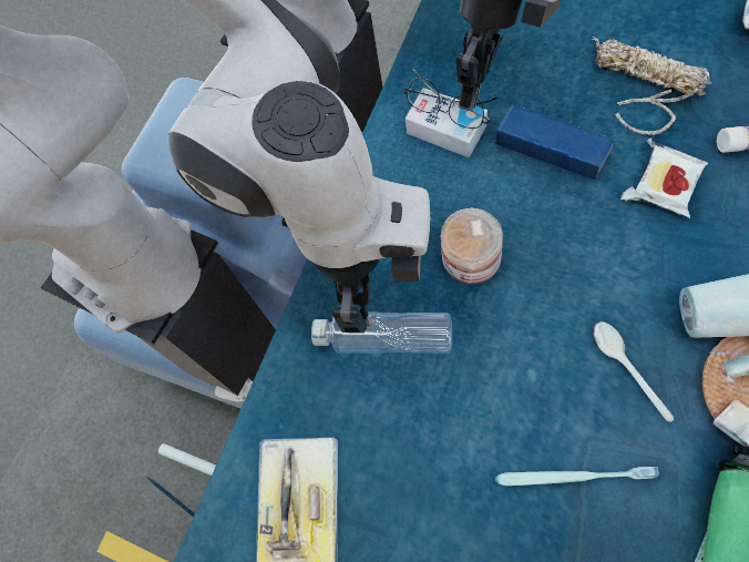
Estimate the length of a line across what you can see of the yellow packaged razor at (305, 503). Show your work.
Actual size: about 9.9 cm
Edge pixels: (257, 503), (337, 503)
Size in the image = 337 - 257 = 80 px
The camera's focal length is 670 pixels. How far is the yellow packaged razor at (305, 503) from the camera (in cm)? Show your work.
Depth = focal length * actual size / size in the image = 670 * 9.9 / 80 = 82.9 cm
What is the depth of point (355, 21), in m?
1.132
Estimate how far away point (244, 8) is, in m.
0.555
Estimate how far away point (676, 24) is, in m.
1.068
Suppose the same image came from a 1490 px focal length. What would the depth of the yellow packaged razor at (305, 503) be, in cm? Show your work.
Depth = focal length * actual size / size in the image = 1490 * 9.9 / 80 = 184.4 cm
